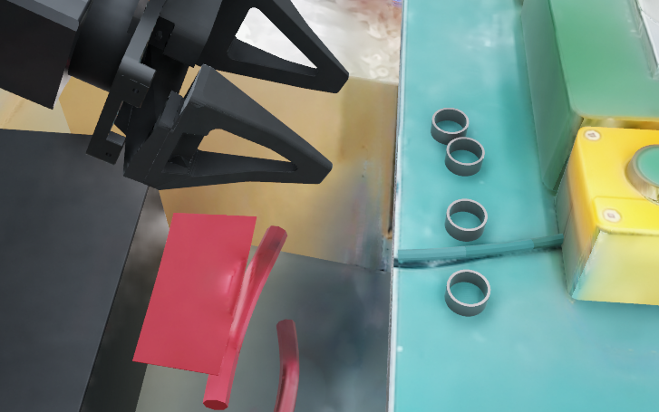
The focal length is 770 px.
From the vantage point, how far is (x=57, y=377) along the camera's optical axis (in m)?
0.903

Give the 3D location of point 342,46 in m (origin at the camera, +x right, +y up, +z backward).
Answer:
(0.021, 0.259, -1.252)

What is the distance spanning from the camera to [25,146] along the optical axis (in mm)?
1127

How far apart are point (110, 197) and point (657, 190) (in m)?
0.852

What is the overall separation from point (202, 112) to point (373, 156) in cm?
79.6

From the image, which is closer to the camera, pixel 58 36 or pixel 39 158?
pixel 58 36

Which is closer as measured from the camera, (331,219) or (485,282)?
(485,282)

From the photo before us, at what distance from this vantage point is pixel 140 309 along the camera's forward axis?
3.551 feet

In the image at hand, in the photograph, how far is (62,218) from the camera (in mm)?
1046

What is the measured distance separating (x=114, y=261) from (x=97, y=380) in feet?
0.515

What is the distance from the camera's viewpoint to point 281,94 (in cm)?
104.4

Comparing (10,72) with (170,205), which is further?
(170,205)

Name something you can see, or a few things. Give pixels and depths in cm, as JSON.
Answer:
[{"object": "metal ring", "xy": [444, 113], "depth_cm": 45.3}]

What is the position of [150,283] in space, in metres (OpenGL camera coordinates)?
(-0.260, -0.113, -1.123)

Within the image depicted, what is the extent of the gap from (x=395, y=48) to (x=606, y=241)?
0.966 m

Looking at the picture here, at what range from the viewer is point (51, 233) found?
103.1 cm

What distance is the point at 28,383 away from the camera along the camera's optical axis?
2.946 ft

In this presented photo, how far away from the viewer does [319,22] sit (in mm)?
1282
